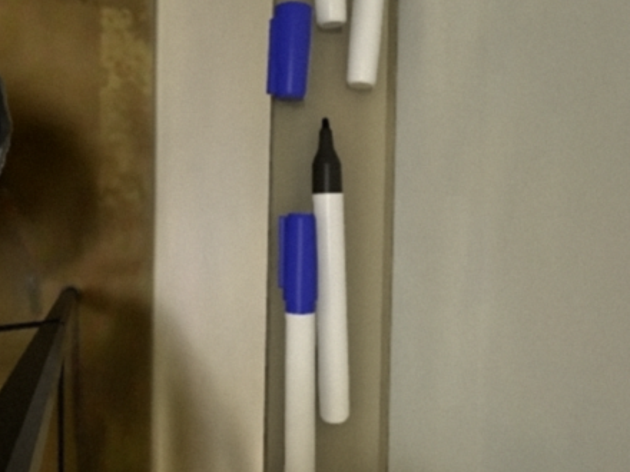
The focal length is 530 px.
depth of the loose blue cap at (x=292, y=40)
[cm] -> 20.4
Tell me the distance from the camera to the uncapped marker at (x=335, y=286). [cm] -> 22.1
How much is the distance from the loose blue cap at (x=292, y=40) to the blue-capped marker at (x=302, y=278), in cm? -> 9.3
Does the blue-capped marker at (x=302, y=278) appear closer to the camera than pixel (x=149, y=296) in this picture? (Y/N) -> Y.
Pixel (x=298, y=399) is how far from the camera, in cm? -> 21.8
